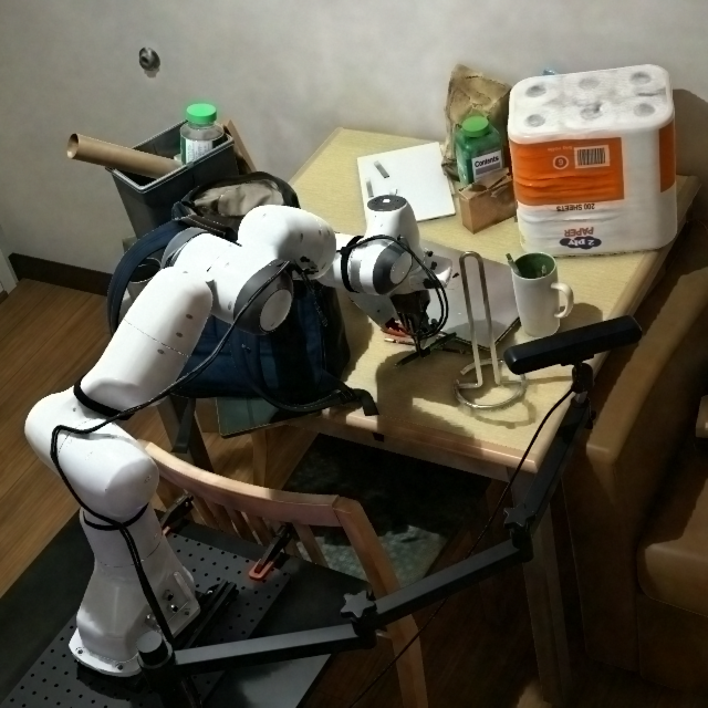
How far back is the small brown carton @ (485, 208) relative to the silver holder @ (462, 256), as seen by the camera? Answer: Roughly 0.54 metres
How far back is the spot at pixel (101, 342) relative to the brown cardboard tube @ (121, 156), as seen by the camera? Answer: Roughly 1.47 metres
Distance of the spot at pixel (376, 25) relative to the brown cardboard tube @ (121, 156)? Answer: Roughly 0.74 metres
